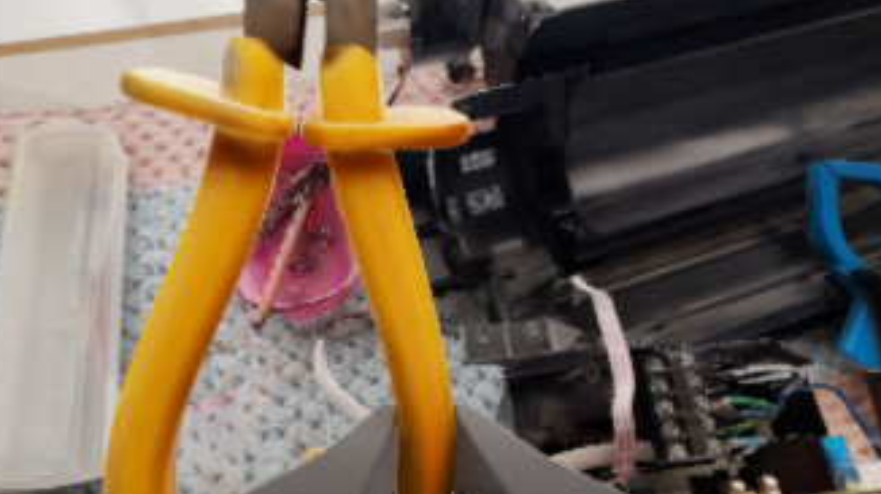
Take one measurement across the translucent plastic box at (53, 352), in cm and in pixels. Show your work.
Real size ≈ 20.8 cm
Edge pixels: (32, 488), (91, 124)
Size in the image = √((91 − 32)² + (488 − 124)²) = 369 px
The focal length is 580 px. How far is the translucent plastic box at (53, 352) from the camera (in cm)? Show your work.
Distance = focal length × real size / size in the image = 580 × 20.8 / 369 = 32.7 cm
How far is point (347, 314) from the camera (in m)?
0.37
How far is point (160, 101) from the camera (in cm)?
6.7
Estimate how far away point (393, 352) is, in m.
0.08
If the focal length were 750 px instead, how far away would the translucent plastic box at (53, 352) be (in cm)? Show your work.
Distance = focal length × real size / size in the image = 750 × 20.8 / 369 = 42.3 cm
